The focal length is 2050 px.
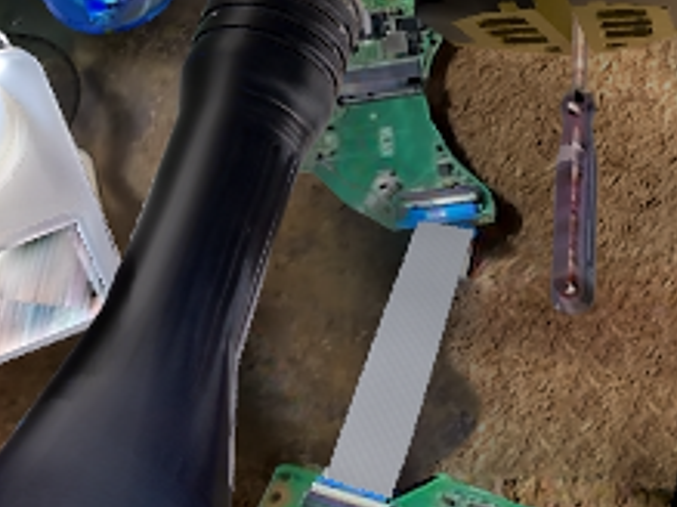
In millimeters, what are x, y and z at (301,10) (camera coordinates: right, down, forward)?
(-9, -58, 492)

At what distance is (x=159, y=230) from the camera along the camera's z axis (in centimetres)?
46.9

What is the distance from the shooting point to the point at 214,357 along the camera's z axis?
1.499 feet

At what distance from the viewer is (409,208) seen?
0.500 m

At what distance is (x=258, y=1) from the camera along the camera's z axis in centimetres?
49.2

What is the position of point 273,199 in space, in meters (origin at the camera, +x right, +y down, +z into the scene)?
(-0.015, -0.013, 0.480)

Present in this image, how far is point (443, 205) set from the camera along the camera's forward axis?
49.9cm

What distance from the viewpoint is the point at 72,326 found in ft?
1.623

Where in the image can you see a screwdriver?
(579, 298)

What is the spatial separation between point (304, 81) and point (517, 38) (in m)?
0.054

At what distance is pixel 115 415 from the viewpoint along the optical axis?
0.444m

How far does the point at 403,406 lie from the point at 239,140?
73mm

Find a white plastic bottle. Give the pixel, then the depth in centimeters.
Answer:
(4,255), 46.1 centimeters

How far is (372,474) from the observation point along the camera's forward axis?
462 millimetres
